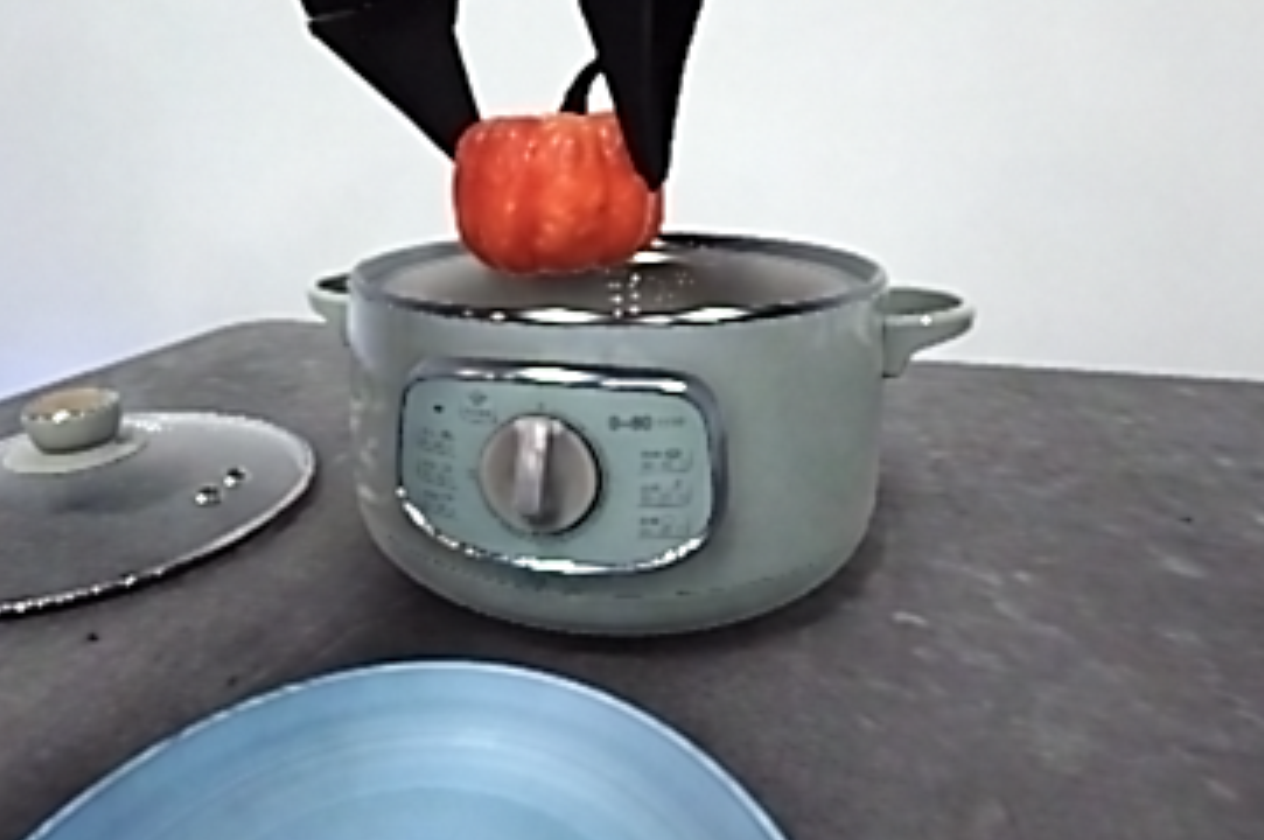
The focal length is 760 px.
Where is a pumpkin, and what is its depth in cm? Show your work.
Location: (575, 187)
Endpoints: (462, 238), (626, 152)
Apparent span = √((626 − 462)² + (238 − 152)²) = 185 px
Actual span ≈ 6.3 cm
Distance from the camera = focal length × actual span / apparent span = 760 × 6.3 / 185 = 25.9 cm
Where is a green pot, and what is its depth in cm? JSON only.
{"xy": [691, 498], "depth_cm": 24.5}
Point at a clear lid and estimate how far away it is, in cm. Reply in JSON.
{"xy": [99, 509], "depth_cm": 36.1}
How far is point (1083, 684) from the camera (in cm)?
27.1
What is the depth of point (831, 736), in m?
0.250
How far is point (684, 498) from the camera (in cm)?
24.5
